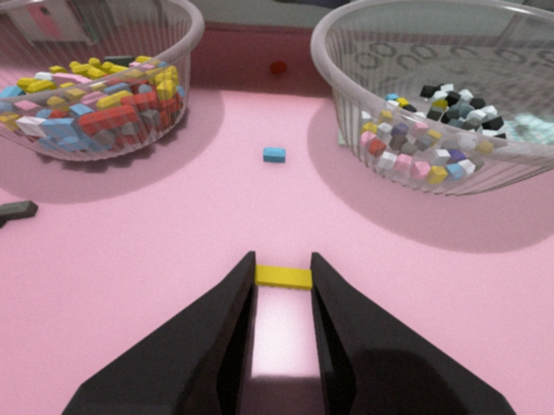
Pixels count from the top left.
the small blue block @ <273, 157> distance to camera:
15.6 centimeters
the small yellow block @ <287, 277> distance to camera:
10.8 centimeters
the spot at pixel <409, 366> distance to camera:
4.4 centimeters
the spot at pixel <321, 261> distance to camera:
9.6 centimeters
